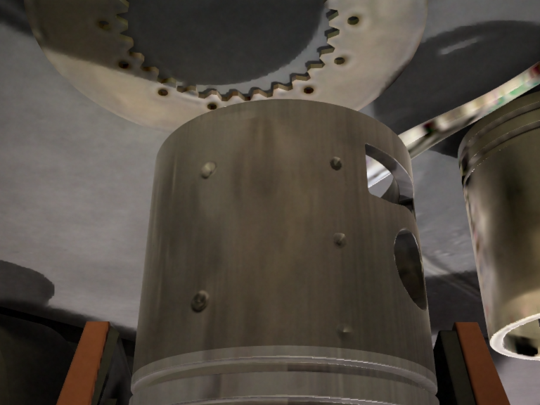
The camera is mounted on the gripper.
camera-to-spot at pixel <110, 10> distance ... 15.1 cm
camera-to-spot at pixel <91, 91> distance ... 17.8 cm
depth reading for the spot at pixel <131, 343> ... 40.5 cm
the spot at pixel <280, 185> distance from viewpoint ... 11.0 cm
